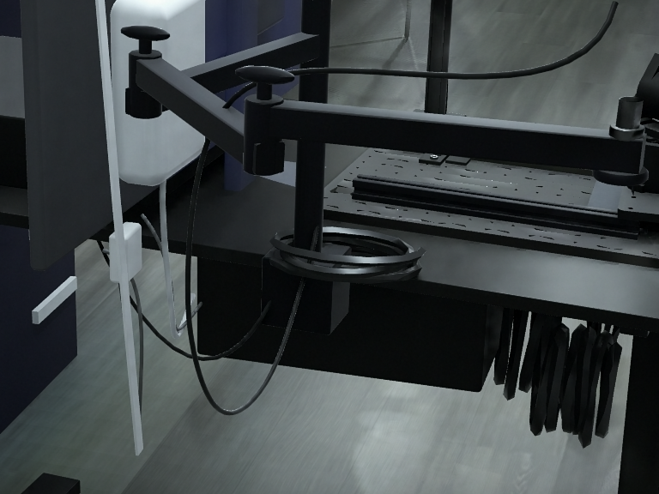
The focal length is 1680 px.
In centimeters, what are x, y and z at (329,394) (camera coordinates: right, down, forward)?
(0.1, 29.1, 332.0)

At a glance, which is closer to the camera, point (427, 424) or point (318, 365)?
point (318, 365)

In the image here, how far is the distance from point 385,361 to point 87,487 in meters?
1.174

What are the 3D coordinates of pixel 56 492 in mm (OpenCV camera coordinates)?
(-449, 403, 2753)

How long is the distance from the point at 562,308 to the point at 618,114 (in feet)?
1.896

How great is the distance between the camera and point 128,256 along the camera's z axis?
1639 millimetres

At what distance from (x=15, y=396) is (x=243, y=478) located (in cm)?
48.7

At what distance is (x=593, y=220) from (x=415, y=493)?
116.6cm

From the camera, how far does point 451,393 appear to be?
333.9 cm

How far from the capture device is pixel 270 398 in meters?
3.295

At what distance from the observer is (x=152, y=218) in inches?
76.33

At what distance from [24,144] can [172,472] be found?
3.733ft

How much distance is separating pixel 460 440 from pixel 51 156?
1659 mm

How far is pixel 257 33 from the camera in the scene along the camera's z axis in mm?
2076

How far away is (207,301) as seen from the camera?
76.75 inches

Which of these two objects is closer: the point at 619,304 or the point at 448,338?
the point at 619,304

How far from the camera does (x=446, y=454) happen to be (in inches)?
121.86

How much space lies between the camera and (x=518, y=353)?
192.4 centimetres

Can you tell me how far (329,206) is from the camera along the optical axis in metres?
1.961

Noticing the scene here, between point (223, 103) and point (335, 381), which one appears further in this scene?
point (335, 381)

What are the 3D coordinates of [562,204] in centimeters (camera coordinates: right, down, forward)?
(26.7, -4.9, 192.2)

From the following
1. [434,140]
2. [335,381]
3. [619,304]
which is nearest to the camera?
[434,140]

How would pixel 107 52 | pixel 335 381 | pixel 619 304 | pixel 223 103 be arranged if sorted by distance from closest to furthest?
pixel 223 103 → pixel 107 52 → pixel 619 304 → pixel 335 381
